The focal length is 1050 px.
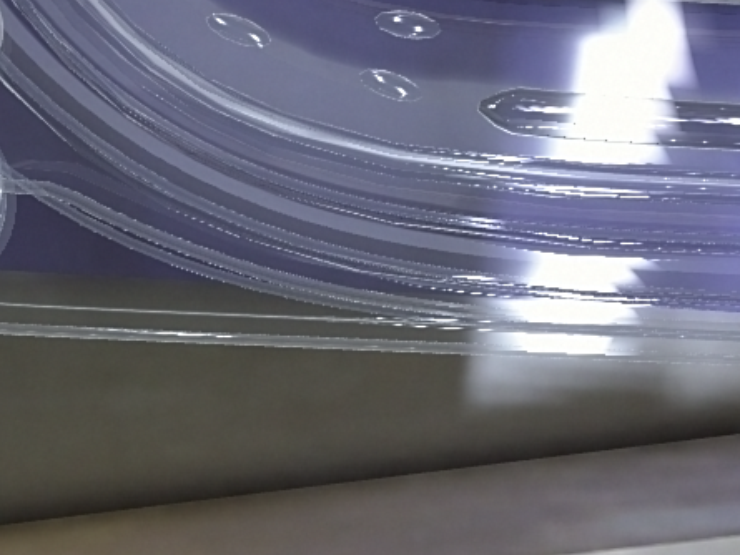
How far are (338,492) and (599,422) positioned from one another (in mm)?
39

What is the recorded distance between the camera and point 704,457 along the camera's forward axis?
14.8 centimetres

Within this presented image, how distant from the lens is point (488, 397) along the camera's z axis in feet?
0.500

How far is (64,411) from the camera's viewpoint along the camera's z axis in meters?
0.151

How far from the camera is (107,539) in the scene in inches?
5.81

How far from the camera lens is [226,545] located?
142 millimetres

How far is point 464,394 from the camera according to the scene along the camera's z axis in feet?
0.499

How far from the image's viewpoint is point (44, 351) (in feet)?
0.483

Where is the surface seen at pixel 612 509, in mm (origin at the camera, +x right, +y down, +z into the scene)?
(32, 31, 139)

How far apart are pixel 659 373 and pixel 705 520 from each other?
2.5 centimetres

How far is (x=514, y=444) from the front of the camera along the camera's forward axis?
0.509ft

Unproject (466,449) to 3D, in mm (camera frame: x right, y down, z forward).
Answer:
(14, 26, 155)

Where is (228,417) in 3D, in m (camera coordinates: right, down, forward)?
(-0.021, 0.021, 0.152)

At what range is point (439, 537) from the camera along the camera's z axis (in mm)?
138
